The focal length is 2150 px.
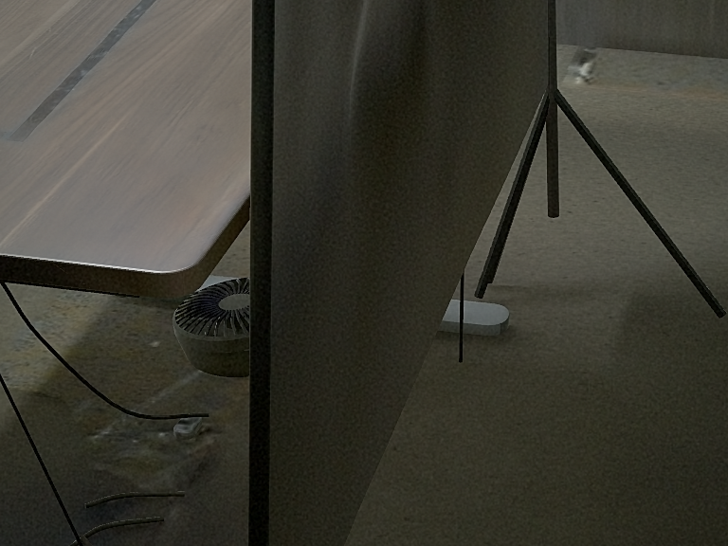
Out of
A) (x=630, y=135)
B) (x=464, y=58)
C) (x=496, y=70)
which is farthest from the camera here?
(x=630, y=135)

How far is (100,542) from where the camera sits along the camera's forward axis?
9.714 feet

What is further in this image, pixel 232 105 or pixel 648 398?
pixel 648 398

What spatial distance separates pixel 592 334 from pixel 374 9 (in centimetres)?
132.5

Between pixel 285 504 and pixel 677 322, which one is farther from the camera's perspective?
pixel 677 322

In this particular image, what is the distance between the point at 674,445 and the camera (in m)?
3.15

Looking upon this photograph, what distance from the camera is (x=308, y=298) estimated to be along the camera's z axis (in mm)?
2028

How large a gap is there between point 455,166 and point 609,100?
62.47 inches

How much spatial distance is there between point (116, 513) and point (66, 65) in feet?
3.25

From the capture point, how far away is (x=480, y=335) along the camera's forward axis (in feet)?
11.29

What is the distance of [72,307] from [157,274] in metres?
1.78

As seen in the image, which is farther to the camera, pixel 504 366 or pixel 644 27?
pixel 644 27

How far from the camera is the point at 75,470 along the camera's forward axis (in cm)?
312.1

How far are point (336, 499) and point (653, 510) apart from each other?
0.88 metres

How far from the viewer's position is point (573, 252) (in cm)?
368.5

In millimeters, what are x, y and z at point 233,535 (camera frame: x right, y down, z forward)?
(-180, 362, 2970)

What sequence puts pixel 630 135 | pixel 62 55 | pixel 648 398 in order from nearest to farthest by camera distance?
pixel 62 55 < pixel 648 398 < pixel 630 135

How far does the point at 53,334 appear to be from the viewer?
3474mm

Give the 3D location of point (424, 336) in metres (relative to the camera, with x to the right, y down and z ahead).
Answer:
(0.073, 0.078, 2.618)

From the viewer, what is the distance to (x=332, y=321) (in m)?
2.14

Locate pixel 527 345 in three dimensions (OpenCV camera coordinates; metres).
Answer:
(0.259, 0.115, 3.410)

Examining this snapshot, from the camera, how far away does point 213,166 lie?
1.98m

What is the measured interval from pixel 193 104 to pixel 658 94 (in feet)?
7.54
